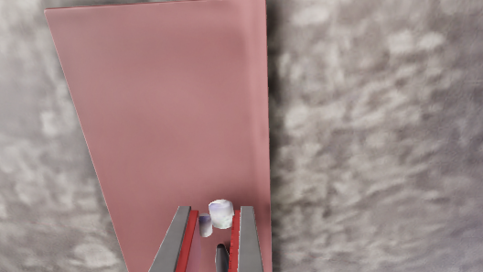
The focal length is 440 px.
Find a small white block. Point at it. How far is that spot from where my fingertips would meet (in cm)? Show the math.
Where the fingertips would meet: at (216, 236), depth ≈ 16.8 cm
Small white block: at (222, 213), depth ≈ 16.2 cm
Ahead = object depth - fingertip depth = 16.2 - 16.8 = -0.6 cm
Right of the fingertips ≈ 0.3 cm
Down from the fingertips ≈ -1.0 cm
Total distance = sqrt(ahead^2 + right^2 + down^2) = sqrt((-0.6)^2 + 0.3^2 + (-1.0)^2) = 1.2 cm
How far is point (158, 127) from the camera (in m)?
0.16
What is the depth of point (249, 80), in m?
0.15
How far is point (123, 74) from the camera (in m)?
0.15
